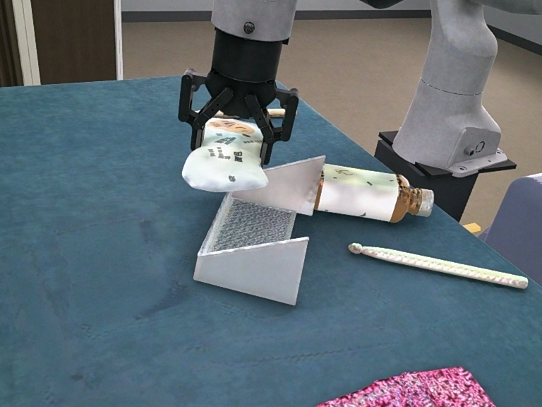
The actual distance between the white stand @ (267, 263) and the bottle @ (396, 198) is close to 0.261 metres.
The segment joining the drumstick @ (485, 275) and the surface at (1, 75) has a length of 1.193 metres.
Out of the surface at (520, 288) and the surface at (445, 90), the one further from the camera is the surface at (445, 90).
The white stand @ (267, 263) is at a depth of 0.595 metres.
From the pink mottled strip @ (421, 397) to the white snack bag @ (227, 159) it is 0.331 metres.
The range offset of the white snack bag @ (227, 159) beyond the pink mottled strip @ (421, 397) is 0.090 metres.
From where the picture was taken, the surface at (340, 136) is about 1.030 metres away.
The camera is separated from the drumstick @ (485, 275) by 0.695 metres.
